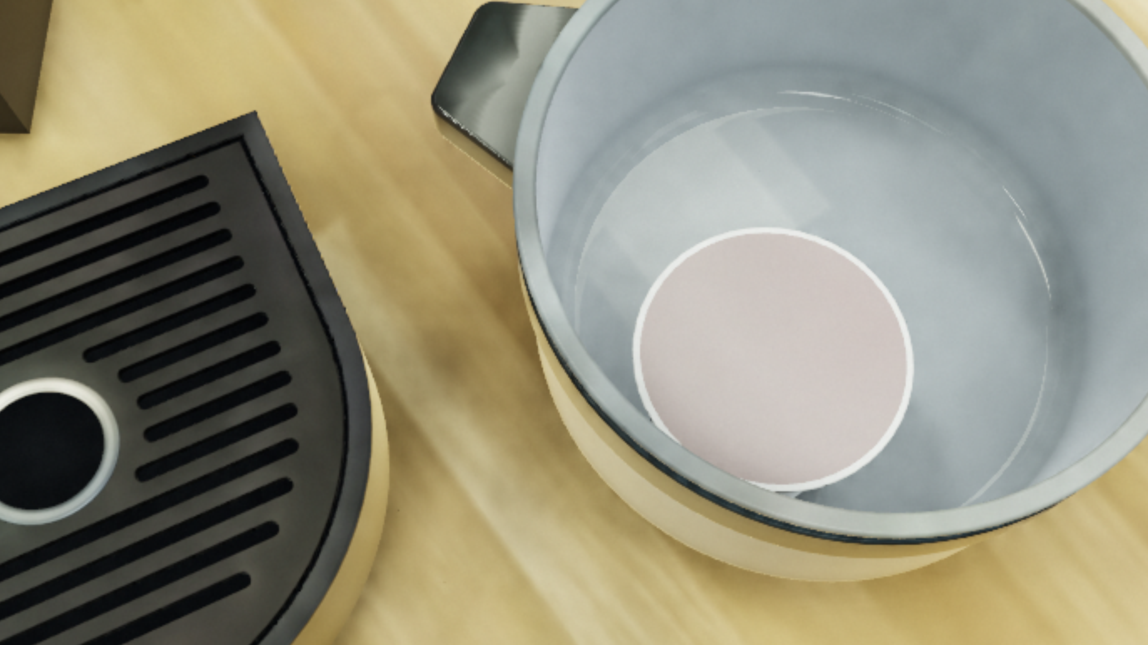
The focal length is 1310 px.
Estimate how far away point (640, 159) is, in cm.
29.6
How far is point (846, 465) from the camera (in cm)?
22.7
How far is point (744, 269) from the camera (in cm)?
23.9
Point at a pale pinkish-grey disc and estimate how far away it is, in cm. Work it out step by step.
Position in the image: (769, 346)
Opposite edges: (648, 292), (902, 418)
Size in the image = sqrt((902 - 648)^2 + (418 - 292)^2) = 284 px
Real size ≈ 5.0 cm
Distance = focal length * real size / size in the image = 1310 * 5.0 / 284 = 23.1 cm
